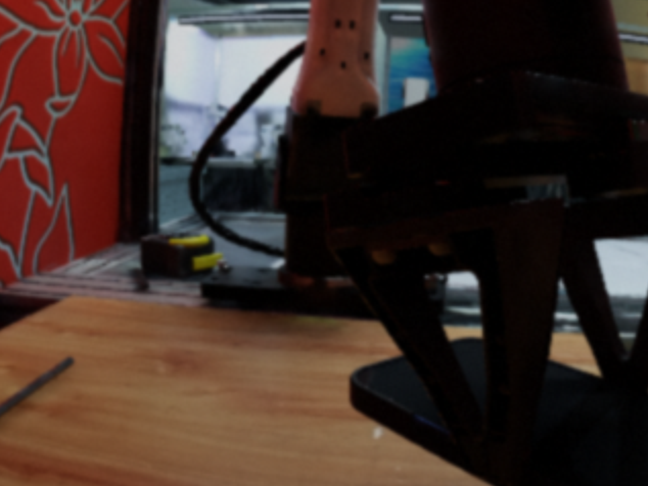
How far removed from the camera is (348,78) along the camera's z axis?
1.423ft

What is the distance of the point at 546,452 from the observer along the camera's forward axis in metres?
0.16

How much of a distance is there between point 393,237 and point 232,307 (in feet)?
1.25

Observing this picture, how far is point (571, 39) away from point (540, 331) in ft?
0.25

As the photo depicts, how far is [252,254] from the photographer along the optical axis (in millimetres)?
735

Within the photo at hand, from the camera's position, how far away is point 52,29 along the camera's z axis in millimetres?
586

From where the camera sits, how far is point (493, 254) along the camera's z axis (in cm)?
13.7

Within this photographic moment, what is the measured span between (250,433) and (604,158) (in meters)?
0.21

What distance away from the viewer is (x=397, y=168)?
6.08 inches

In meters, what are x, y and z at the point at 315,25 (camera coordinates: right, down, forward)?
(-0.009, -0.156, 0.424)

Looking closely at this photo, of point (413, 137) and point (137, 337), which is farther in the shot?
point (137, 337)

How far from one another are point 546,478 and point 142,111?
721 millimetres

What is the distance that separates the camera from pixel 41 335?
41.0cm

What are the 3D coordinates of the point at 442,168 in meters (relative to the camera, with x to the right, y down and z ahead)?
(0.027, -0.018, 0.141)

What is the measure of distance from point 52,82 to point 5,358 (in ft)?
1.14

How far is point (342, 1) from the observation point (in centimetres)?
41.5

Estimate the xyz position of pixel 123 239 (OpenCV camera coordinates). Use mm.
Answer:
(-268, -6, 793)

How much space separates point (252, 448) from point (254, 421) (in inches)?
1.07

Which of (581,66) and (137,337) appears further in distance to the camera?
(137,337)

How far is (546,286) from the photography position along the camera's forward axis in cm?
13.0
